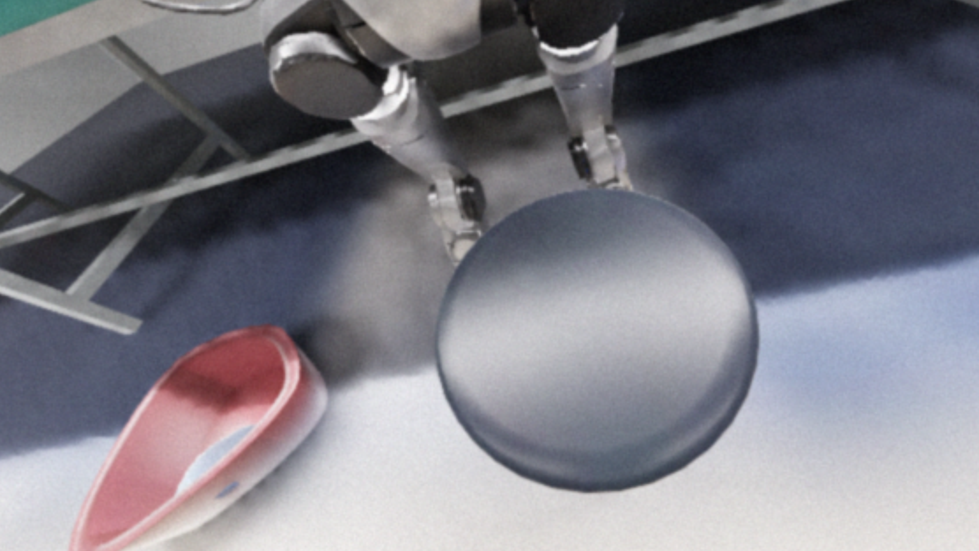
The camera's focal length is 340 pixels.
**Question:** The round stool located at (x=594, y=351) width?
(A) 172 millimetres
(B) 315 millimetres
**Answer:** (B) 315 millimetres

